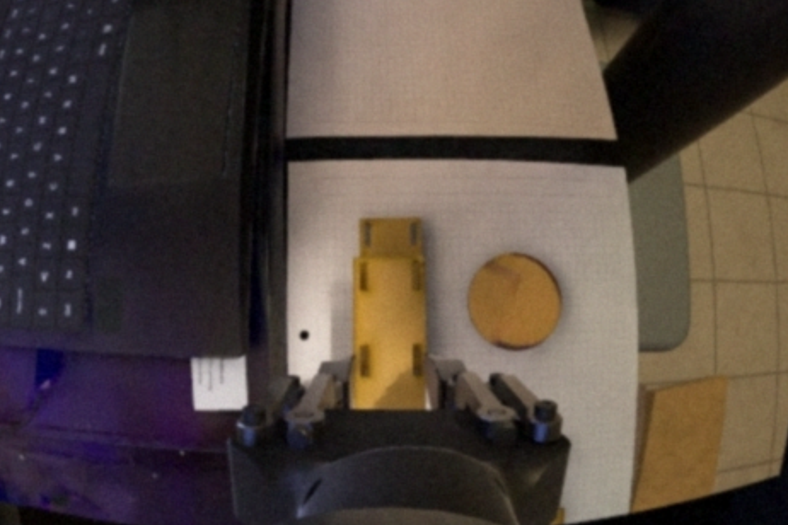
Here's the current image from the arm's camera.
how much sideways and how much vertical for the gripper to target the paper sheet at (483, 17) Needs 67 mm right and 208 mm up to point at the paper sheet at (483, 17).
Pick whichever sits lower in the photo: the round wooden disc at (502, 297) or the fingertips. In the photo, the fingertips appear lower than the round wooden disc at (502, 297).
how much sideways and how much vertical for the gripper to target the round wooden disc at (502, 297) Needs 65 mm right and 25 mm up to point at the round wooden disc at (502, 297).
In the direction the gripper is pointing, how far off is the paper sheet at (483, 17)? Around 89 mm to go.
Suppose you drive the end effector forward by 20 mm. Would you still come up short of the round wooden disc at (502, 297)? yes
